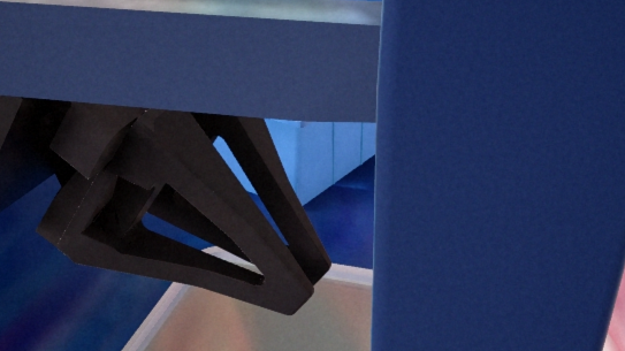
Given the spot at [417, 139] and the spot at [81, 138], return the one farther from the camera.
spot at [81, 138]
How far back from the lens is the spot at [220, 220], in cm?
24.2
Compute the depth of the spot at [532, 176] in camera coordinates. (in cm)
12.0
distance camera the spot at [512, 256]
(in cm)
12.5
